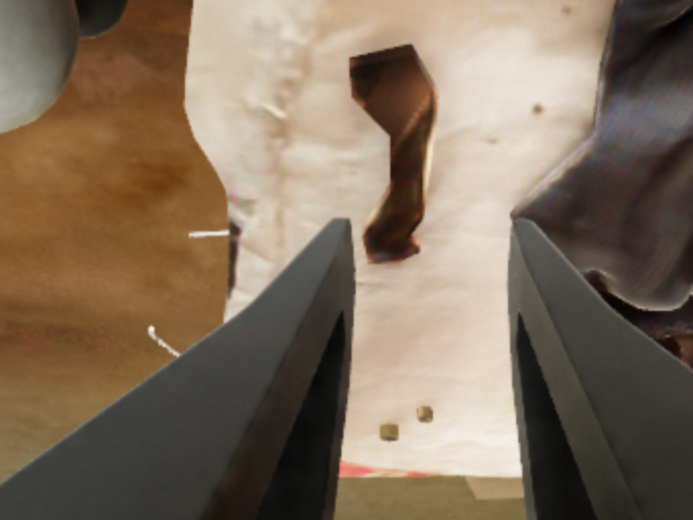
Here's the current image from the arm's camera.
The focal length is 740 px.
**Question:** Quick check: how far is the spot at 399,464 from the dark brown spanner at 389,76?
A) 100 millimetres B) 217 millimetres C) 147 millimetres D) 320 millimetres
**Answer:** B) 217 millimetres

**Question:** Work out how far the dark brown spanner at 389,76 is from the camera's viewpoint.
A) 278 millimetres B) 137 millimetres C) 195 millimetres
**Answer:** B) 137 millimetres

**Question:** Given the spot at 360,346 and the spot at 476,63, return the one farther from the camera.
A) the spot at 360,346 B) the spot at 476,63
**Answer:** A) the spot at 360,346

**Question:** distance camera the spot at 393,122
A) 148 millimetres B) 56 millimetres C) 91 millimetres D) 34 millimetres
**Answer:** A) 148 millimetres

